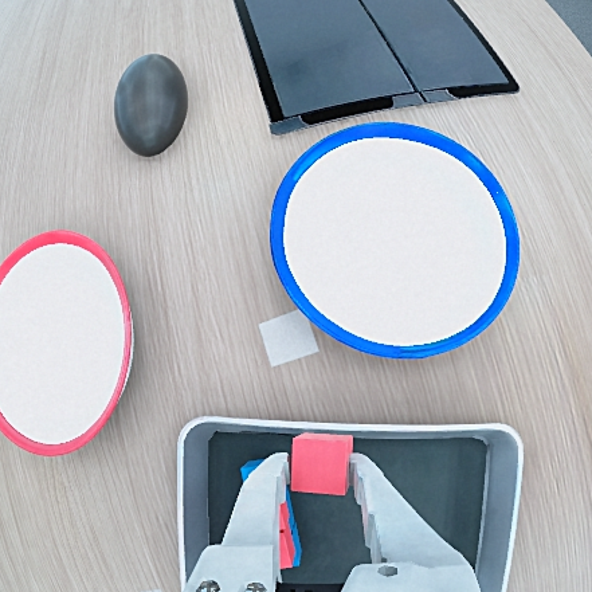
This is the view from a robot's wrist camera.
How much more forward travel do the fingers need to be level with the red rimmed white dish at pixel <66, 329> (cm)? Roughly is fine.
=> About 9 cm
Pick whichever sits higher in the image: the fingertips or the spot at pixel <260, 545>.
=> The fingertips
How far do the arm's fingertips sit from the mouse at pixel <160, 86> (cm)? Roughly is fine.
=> About 27 cm
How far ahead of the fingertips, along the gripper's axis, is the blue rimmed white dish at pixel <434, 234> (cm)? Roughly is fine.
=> About 12 cm
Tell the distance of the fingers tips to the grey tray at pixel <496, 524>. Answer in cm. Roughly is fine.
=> About 14 cm
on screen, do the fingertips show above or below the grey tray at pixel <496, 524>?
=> Above
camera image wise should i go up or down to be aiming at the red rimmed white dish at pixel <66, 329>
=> Up
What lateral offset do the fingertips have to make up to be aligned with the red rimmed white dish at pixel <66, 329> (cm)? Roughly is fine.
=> Left: 17 cm
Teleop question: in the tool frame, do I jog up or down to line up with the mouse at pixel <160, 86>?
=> Up
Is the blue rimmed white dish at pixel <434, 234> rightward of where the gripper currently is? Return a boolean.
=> True
